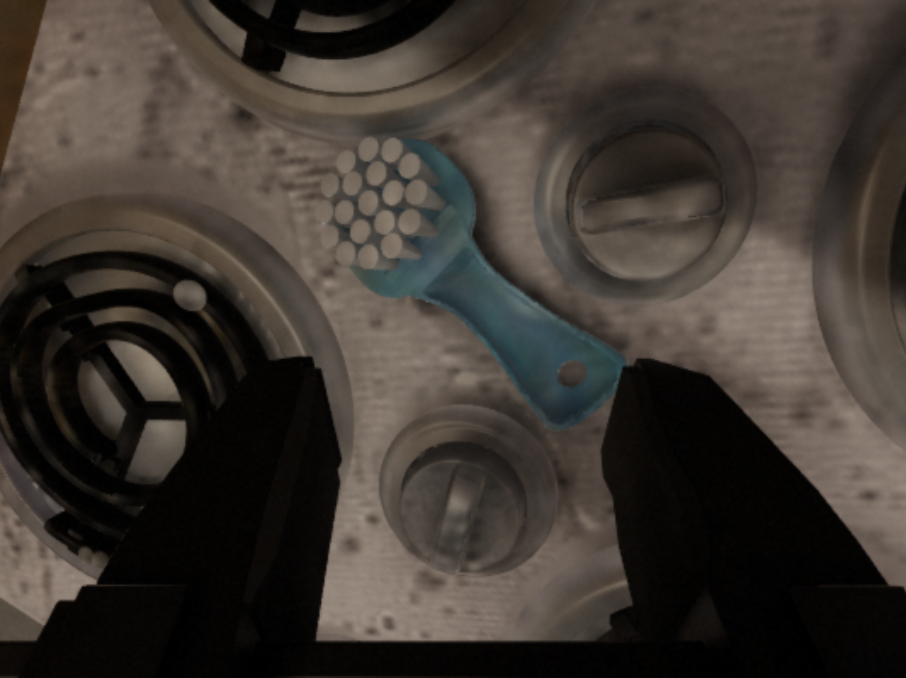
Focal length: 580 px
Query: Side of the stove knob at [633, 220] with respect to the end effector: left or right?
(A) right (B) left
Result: A
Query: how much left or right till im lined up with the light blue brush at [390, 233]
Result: Left 1.7 centimeters.
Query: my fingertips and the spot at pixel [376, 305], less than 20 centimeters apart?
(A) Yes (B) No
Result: A
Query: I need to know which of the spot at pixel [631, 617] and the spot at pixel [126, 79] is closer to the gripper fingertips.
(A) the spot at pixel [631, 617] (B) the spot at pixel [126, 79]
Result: A
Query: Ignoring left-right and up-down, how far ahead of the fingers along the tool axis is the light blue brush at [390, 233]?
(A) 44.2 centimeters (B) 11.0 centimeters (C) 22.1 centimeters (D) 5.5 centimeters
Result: D
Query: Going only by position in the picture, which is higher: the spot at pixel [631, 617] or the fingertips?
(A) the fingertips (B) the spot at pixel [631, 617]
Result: A
